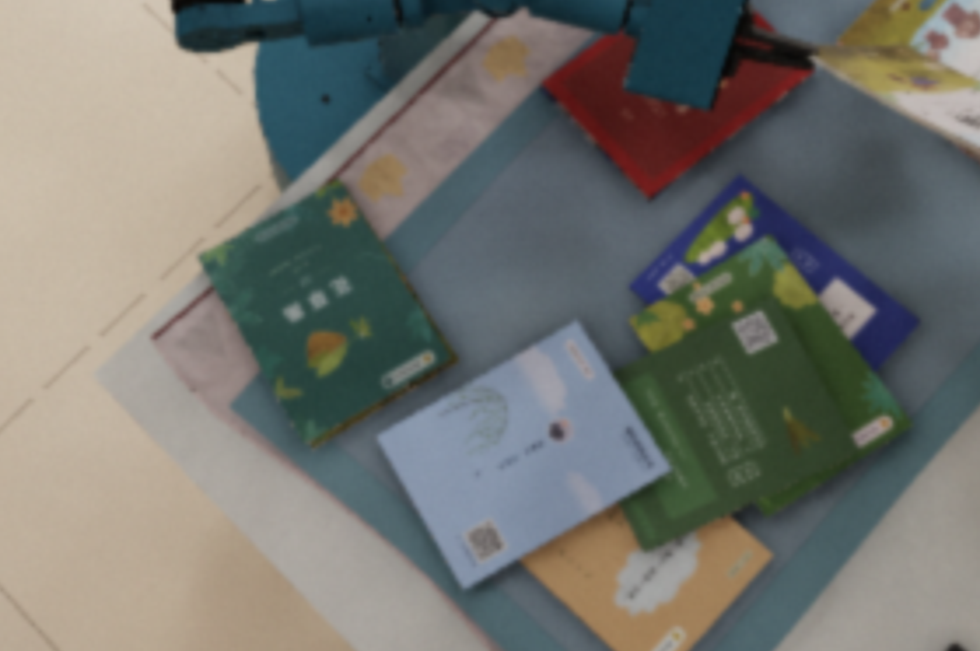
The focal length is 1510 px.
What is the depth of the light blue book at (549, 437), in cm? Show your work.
True span ≈ 22.7 cm
Edges: (420, 513), (624, 395)
Apparent span = sqrt((624 - 420)^2 + (513 - 395)^2) = 236 px
Distance from the camera = focal length * true span / apparent span = 1510 * 22.7 / 236 = 145.2 cm
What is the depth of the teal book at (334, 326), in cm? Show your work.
True span ≈ 22.7 cm
Edges: (271, 217), (378, 402)
Apparent span = sqrt((378 - 271)^2 + (402 - 217)^2) = 214 px
Distance from the camera = focal length * true span / apparent span = 1510 * 22.7 / 214 = 160.2 cm
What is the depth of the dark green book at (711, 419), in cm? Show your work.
True span ≈ 16.7 cm
Edges: (676, 343), (751, 503)
Apparent span = sqrt((751 - 676)^2 + (503 - 343)^2) = 177 px
Distance from the camera = focal length * true span / apparent span = 1510 * 16.7 / 177 = 142.5 cm
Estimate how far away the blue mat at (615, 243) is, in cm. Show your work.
True span ≈ 63.0 cm
Edges: (428, 80), (902, 495)
Apparent span = sqrt((902 - 428)^2 + (495 - 80)^2) = 630 px
Distance from the camera = focal length * true span / apparent span = 1510 * 63.0 / 630 = 151.0 cm
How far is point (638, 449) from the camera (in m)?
1.441
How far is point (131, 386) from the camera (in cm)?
152.4
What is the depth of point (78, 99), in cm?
247.8
